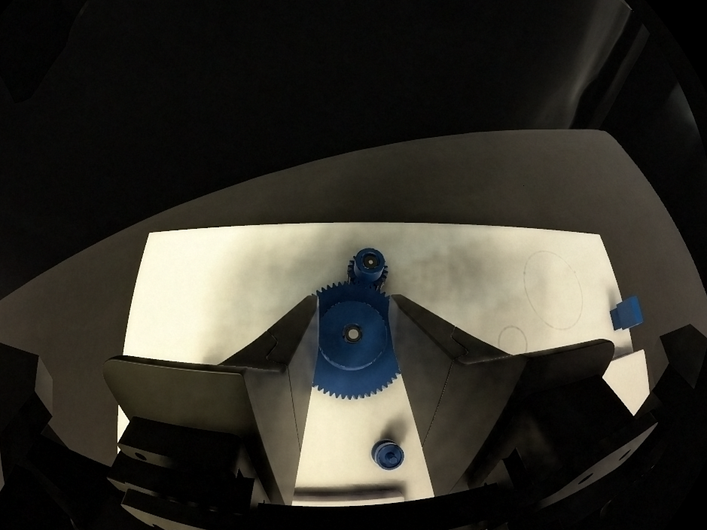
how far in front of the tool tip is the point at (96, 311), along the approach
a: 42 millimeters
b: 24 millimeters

a

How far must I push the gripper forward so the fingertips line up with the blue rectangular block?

12 millimeters

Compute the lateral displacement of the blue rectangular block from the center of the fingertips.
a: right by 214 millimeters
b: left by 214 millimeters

a

